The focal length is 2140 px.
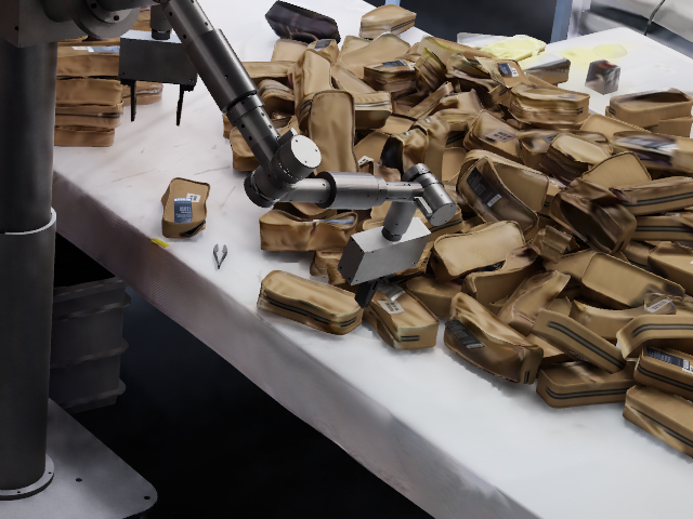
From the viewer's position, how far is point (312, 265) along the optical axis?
404.2cm

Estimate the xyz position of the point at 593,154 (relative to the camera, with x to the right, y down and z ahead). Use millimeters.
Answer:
(484, -207, 4191)

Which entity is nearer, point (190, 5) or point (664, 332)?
point (190, 5)

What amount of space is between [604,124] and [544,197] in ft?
1.244

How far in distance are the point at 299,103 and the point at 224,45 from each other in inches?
38.68

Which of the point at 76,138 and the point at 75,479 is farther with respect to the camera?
the point at 76,138

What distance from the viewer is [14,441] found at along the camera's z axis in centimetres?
398.9

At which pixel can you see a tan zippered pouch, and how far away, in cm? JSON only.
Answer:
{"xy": [192, 209], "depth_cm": 413.8}

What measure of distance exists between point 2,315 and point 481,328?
86.1 centimetres

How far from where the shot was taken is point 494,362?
374.7cm

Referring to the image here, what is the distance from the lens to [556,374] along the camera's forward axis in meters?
3.702

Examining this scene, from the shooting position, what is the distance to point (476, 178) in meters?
4.053

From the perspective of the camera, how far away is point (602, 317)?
3.777 m

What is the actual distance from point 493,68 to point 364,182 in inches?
42.93

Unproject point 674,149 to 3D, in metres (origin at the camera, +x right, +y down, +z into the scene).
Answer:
(0.655, -0.220, 4.279)

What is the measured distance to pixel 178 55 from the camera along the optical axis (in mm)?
4033

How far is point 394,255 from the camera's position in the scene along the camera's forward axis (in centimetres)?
366.3
